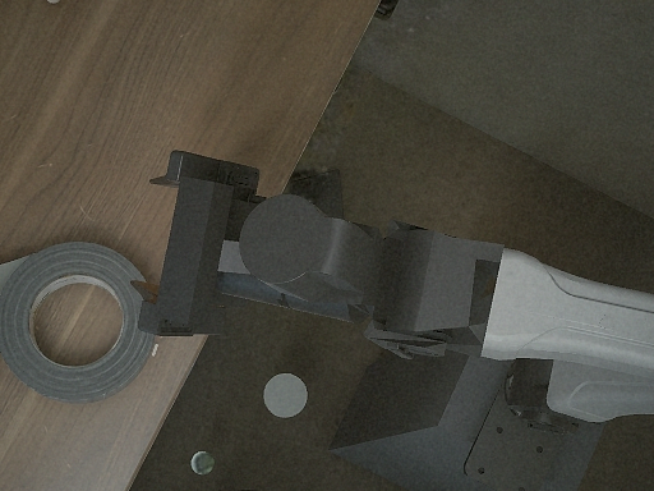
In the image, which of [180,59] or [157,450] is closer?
[180,59]

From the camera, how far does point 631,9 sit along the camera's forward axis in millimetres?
1654

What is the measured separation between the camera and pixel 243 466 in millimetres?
2112

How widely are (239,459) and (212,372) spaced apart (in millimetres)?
135

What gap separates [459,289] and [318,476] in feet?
4.17

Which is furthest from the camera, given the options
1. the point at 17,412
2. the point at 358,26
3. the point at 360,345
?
the point at 360,345

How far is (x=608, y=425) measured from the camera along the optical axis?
7.174ft

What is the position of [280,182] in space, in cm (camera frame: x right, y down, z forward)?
(-4.3, -5.8, 130.1)

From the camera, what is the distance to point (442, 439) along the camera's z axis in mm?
1358

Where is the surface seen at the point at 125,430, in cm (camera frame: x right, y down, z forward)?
(-17.7, 16.2, 124.8)

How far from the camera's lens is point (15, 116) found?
1283 millimetres

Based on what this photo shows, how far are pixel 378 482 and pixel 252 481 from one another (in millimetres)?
190

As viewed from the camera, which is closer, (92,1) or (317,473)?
(92,1)

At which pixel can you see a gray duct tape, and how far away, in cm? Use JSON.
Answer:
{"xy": [21, 311], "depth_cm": 120.5}

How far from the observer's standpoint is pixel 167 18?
131.5 cm

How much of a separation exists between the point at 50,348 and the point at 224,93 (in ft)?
0.92

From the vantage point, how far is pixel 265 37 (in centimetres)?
132.3

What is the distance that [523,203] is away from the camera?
223.0 cm
